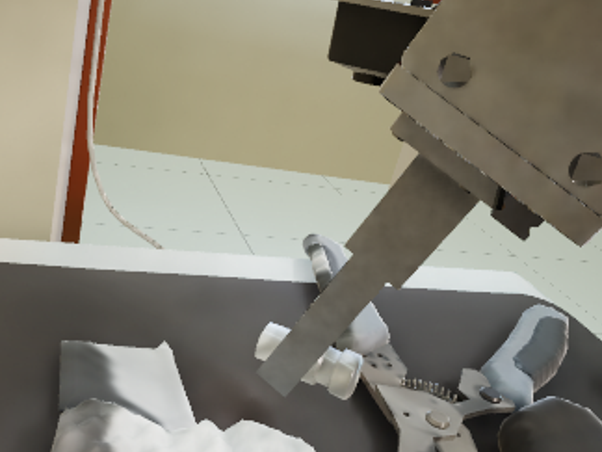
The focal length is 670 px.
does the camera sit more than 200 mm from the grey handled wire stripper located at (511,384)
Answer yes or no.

Yes

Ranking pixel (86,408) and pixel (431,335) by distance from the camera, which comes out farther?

pixel (431,335)

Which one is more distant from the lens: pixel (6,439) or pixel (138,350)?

pixel (138,350)

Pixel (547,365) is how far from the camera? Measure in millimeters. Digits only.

303

